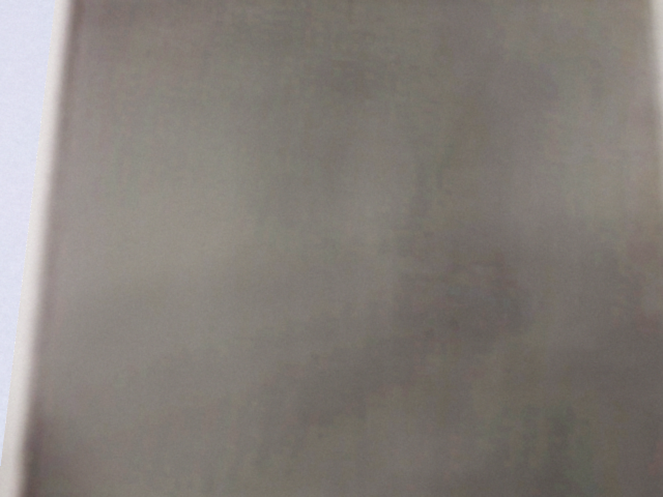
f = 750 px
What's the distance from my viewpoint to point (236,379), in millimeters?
85
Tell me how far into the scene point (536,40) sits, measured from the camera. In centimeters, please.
9.4
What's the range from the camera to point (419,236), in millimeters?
88
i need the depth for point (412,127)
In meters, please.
0.091
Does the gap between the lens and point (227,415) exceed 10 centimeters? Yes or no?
No
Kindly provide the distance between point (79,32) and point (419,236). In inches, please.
2.0
